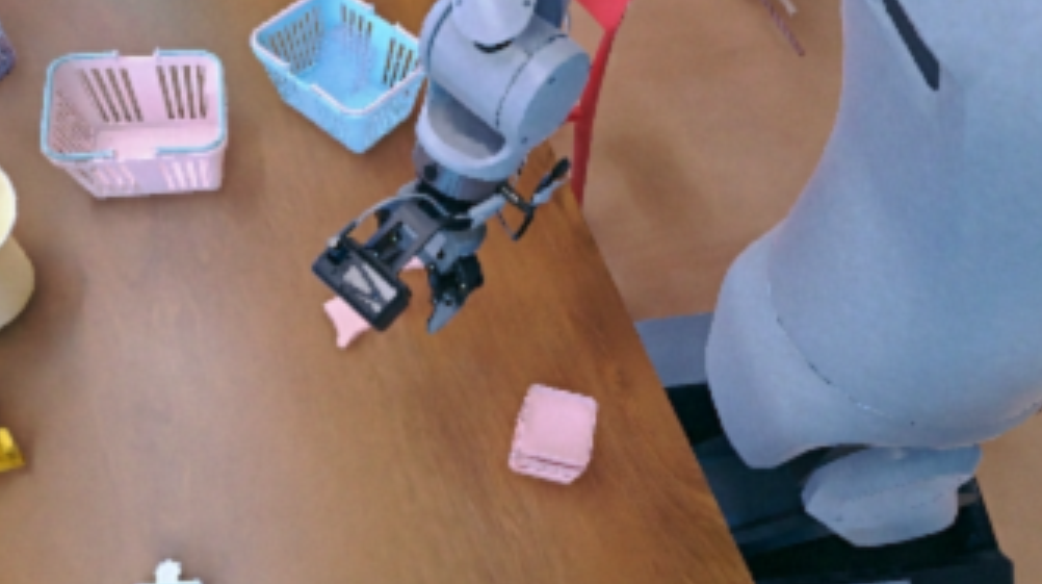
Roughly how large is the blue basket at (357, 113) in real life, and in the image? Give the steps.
Physical span ≈ 16.9 cm
Edge pixels: (277, 15), (409, 112)
Apparent span = √((409 − 277)² + (112 − 15)²) = 164 px
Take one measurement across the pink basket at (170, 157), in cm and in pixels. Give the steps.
Physical span ≈ 13.4 cm
Edge pixels: (134, 56), (134, 193)
Apparent span = 193 − 56 = 137 px
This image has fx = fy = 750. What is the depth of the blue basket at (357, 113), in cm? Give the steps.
Distance from the camera = focal length × physical span / apparent span = 750 × 16.9 / 164 = 77.3 cm
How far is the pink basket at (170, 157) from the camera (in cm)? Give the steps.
Distance from the camera = focal length × physical span / apparent span = 750 × 13.4 / 137 = 73.4 cm
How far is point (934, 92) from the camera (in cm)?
34.1
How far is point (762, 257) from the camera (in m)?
0.61
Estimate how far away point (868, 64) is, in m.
0.40
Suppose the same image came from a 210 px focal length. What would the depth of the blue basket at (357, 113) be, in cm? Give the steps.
Distance from the camera = focal length × physical span / apparent span = 210 × 16.9 / 164 = 21.6 cm
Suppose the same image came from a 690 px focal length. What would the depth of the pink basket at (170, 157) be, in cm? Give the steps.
Distance from the camera = focal length × physical span / apparent span = 690 × 13.4 / 137 = 67.5 cm
